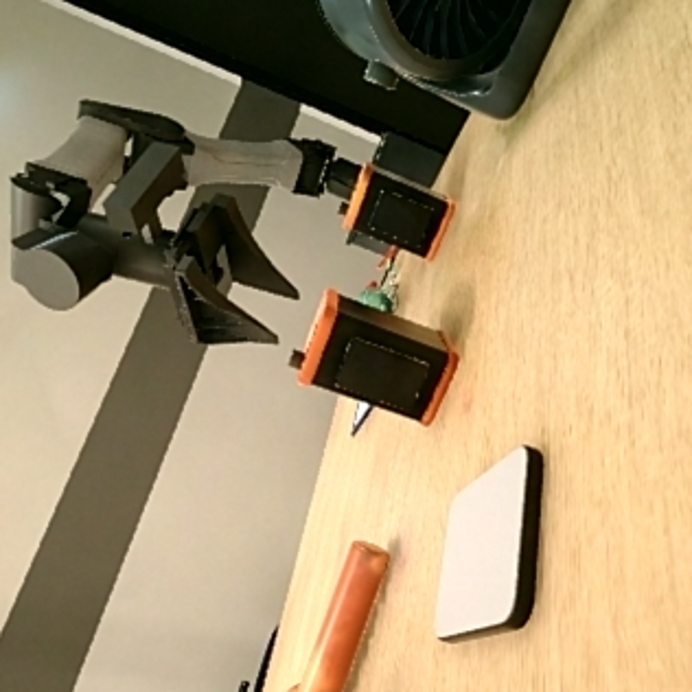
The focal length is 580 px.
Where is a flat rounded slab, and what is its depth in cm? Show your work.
Location: (498, 515)
Edges: (480, 639), (503, 459)
Size in pixels = sqrt((503 - 480)^2 + (639 - 459)^2) = 181 px
Real size: about 6.9 cm
Depth = focal length * real size / size in pixels = 580 * 6.9 / 181 = 22.1 cm
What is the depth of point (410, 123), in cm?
224.6
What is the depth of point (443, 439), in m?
0.35
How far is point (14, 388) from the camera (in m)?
1.83
